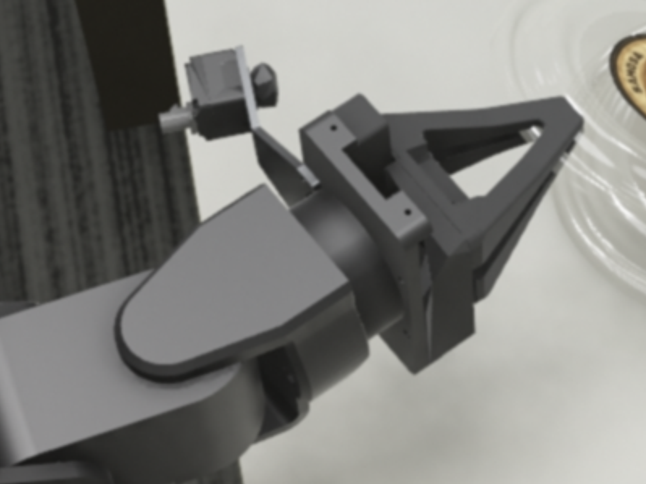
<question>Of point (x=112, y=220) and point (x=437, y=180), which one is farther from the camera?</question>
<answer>Probably point (x=112, y=220).</answer>
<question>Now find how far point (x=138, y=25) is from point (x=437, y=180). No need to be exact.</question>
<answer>Straight line: 1.0 m.</answer>
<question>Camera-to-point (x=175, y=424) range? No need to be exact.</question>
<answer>Roughly 1.0 m.</answer>
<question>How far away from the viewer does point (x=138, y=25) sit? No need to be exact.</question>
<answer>About 2.0 m from the camera.</answer>
